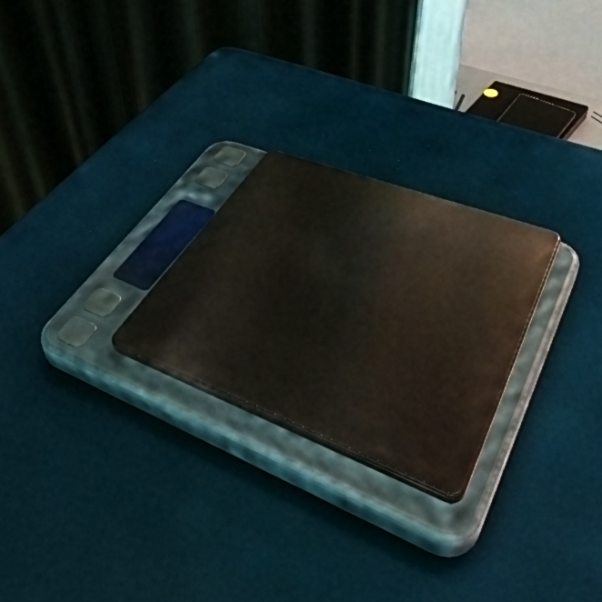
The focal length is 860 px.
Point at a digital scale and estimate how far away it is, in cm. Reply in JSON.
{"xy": [340, 381], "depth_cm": 21.5}
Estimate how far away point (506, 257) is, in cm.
24.2
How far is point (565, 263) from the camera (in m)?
0.247
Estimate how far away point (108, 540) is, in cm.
20.7
